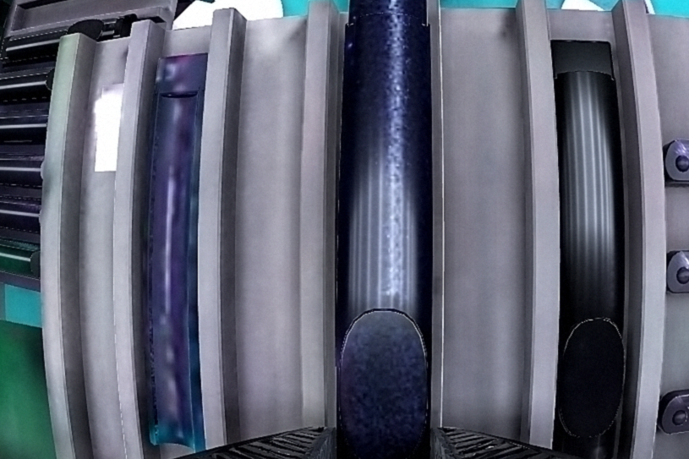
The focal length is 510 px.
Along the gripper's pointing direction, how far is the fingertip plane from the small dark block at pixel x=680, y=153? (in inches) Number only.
0.9

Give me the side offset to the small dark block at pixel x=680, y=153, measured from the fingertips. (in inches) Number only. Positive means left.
-3.5

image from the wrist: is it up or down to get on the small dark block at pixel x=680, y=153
up

